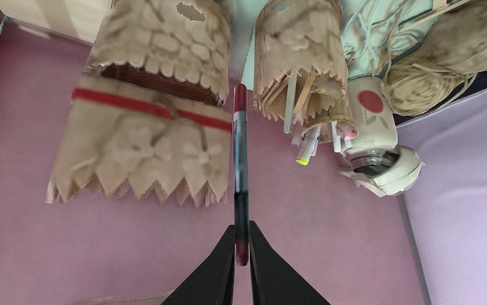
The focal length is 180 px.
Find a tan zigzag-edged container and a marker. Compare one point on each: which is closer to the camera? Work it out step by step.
Tan zigzag-edged container: pixel (187, 147), depth ≈ 15.0 cm
Marker: pixel (240, 215), depth ≈ 10.7 cm
Comparison: 10.7 < 15.0
Closer to the camera: marker
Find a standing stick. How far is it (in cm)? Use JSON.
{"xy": [304, 95], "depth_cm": 22.1}
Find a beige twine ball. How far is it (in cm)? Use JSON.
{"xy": [444, 53], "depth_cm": 19.3}
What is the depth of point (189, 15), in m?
0.16
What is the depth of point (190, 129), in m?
0.15
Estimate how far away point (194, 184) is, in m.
0.15
